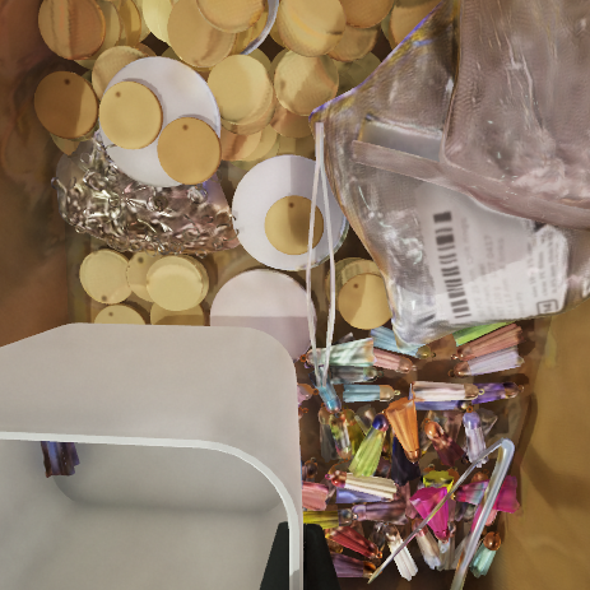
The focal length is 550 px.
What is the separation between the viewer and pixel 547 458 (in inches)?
9.97

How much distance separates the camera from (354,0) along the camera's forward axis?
0.212 meters

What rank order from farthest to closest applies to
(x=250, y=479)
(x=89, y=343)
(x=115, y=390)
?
(x=250, y=479)
(x=89, y=343)
(x=115, y=390)

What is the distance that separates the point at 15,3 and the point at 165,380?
18.4 centimetres

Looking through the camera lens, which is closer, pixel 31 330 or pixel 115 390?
pixel 115 390

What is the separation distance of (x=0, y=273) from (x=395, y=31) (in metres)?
0.190

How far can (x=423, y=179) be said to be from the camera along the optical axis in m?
0.207

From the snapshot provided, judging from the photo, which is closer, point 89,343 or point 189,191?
point 89,343

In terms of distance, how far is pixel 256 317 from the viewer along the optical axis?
0.264 metres

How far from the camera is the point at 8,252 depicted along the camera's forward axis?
23.4 centimetres

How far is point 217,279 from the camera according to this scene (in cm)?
26.3

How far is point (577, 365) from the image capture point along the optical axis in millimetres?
238

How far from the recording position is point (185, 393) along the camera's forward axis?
4.08 inches

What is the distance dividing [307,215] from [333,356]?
0.214ft

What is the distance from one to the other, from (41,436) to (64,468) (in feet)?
0.301

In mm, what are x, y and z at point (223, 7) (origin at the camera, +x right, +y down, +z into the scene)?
(-27, -109, 208)

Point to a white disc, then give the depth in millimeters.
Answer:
(177, 87), 221 millimeters

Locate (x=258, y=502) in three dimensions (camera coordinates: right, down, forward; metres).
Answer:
(-0.012, 0.065, 0.174)

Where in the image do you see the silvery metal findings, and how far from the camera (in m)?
[182, 218], 0.240 m
